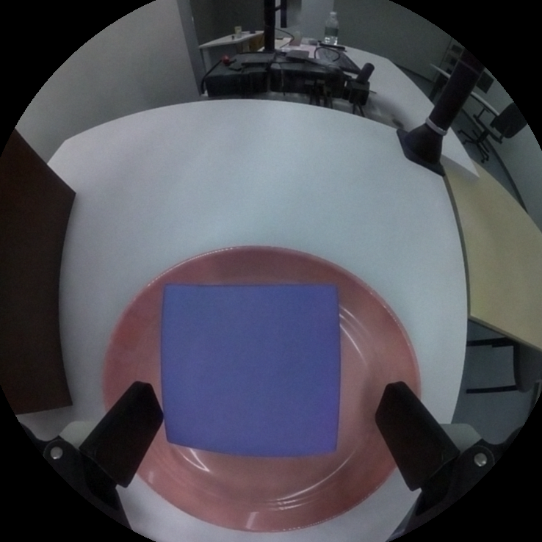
**Question:** Which is closest to the camera between the stool at pixel (489, 341) and the surface at (217, 491)?
**Answer:** surface at (217, 491)

**Question:** The purple cube at pixel (261, 377) — depth (inches)? Just the number.
**Answer:** 2.2

**Question:** Check if the surface at (165, 352) is closer to camera than the surface at (300, 148). (Y/N)
**Answer:** Y

**Question:** Which is nearest the camera out of the surface at (436, 359) and the surface at (130, 197)?
**Answer:** surface at (436, 359)

**Question:** What is the distance between the camera and the surface at (255, 477) (inches)? Just the number.
**Answer:** 3.4

**Question:** From the camera, how far is the surface at (165, 171) (inches)? Just the number.
**Answer:** 6.7

**Question:** Estimate the real-world distance between the purple cube at pixel (261, 377) and the surface at (255, 477). (in inches) Just the number.
**Answer:** 4.4

